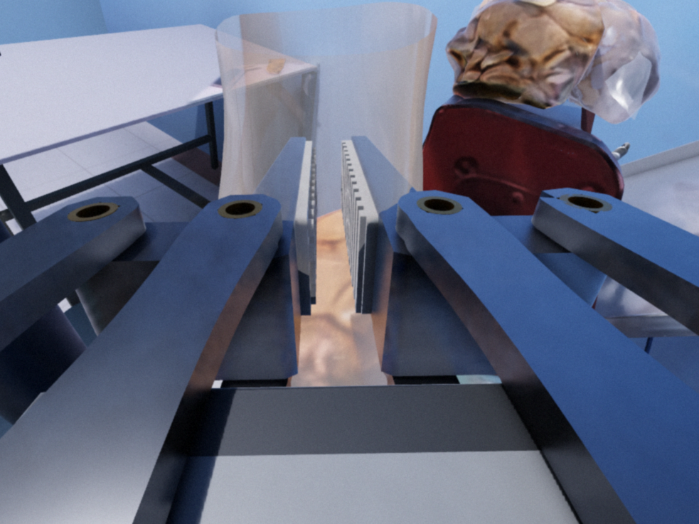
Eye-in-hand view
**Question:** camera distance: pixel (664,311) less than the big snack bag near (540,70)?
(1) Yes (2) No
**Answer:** 1

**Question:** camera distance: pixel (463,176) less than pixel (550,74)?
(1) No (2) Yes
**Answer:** 1

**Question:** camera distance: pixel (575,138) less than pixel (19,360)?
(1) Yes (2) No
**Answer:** 1

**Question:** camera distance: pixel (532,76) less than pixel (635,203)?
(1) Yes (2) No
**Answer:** 1

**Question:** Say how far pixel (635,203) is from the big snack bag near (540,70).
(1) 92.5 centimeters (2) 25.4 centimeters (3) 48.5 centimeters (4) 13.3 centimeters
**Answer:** 3

